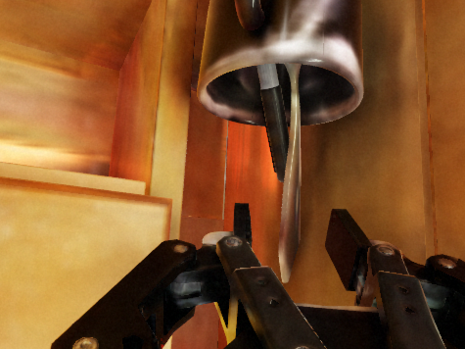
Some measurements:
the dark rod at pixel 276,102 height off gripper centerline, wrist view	up: 5.0 cm
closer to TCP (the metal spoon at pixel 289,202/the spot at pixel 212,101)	the metal spoon at pixel 289,202
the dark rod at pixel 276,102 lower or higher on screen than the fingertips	higher
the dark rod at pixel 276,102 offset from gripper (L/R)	left: 0.2 cm
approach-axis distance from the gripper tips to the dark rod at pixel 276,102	4.8 cm
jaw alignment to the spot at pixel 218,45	left: 3.3 cm / up: 7.8 cm
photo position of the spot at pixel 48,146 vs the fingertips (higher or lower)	higher
